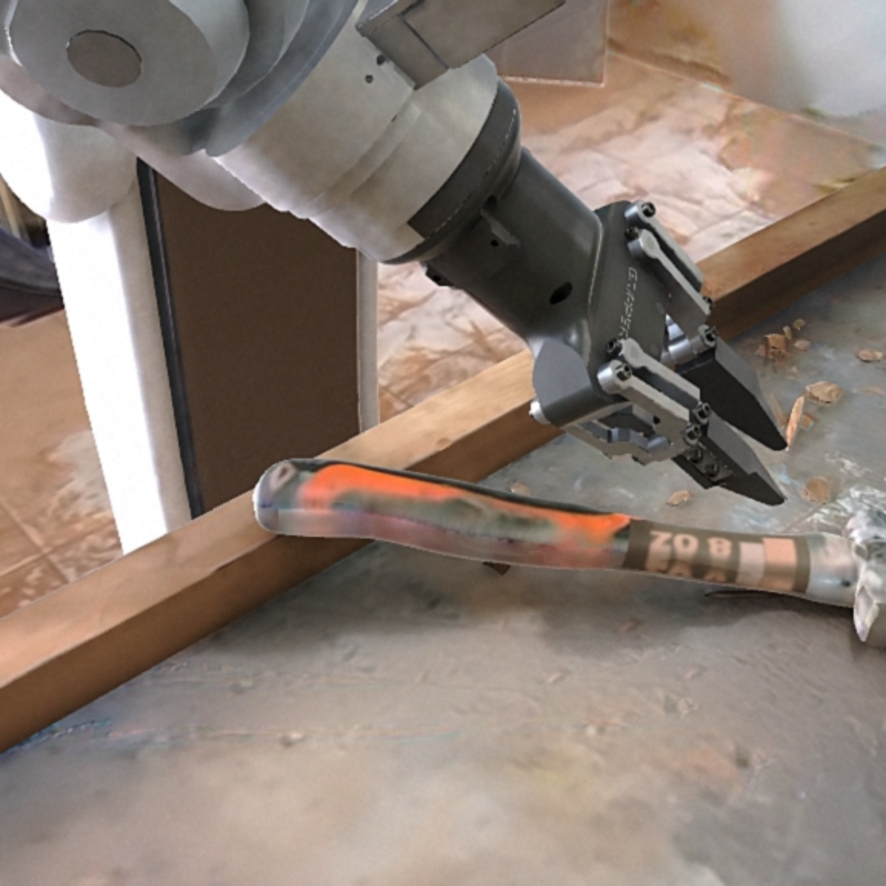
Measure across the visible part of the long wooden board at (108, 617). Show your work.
Physical size ≈ 4.9 cm
Edges: (84, 575), (140, 673)
Apparent size = √((140 - 84)² + (673 - 575)²) = 113 px
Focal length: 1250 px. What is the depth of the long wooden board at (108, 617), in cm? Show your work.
Distance = focal length × physical size / apparent size = 1250 × 4.9 / 113 = 54.2 cm
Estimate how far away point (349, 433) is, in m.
1.030
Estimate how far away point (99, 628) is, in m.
0.514
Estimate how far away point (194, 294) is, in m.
0.829
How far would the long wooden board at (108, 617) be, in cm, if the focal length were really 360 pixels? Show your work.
Distance = focal length × physical size / apparent size = 360 × 4.9 / 113 = 15.6 cm
